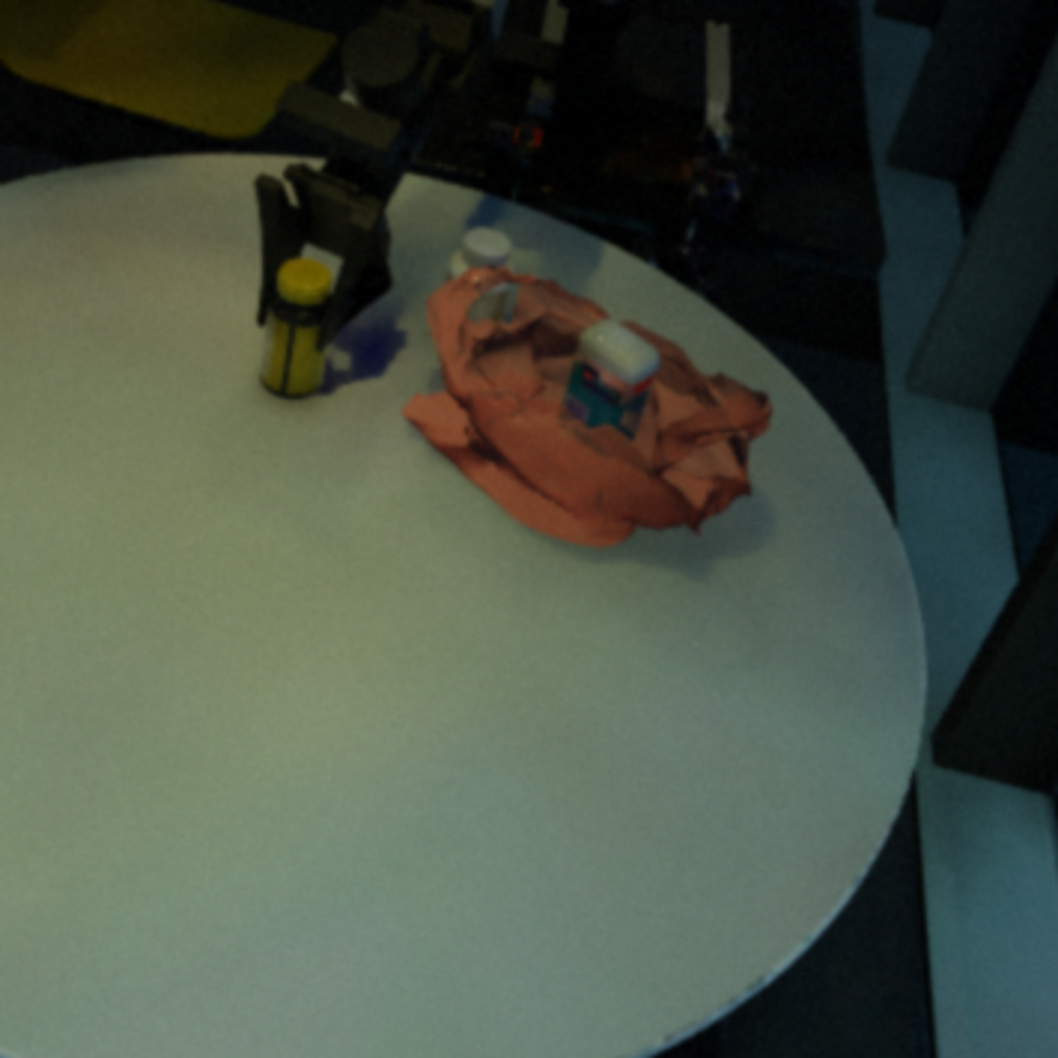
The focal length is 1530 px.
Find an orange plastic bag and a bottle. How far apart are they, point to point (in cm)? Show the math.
Orange plastic bag: pixel (499, 365), depth ≈ 120.1 cm
Bottle: pixel (287, 341), depth ≈ 115.7 cm
Difference in the image plane ≈ 16.2 cm
Depth difference = 120.1 - 115.7 = 4.4 cm
Straight-line distance = √(difference in the image plane² + depth difference²) = √(16.2² + 4.4²) = 16.8 cm
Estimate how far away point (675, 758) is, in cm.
99.3
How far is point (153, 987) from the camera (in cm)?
81.1
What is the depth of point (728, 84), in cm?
174.3
